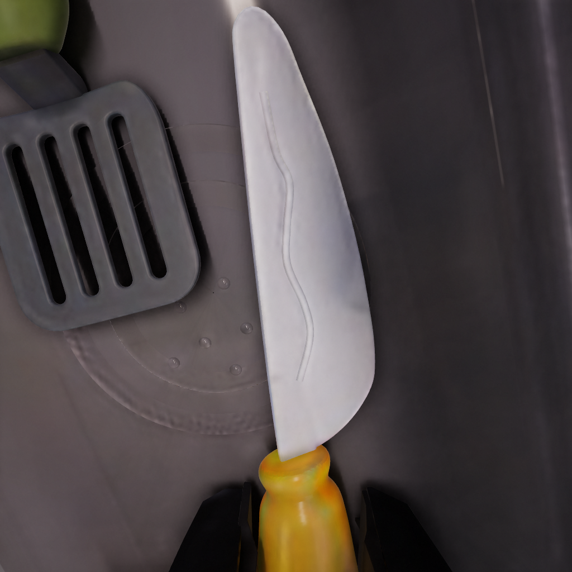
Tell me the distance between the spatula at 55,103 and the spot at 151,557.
0.097 m
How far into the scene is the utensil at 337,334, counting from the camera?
0.080 m
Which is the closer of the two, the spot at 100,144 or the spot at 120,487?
the spot at 100,144
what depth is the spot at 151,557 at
0.104 m
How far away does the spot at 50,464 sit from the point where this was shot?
0.097 m
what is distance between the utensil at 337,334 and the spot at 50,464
0.069 m
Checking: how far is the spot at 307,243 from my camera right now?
0.076 m
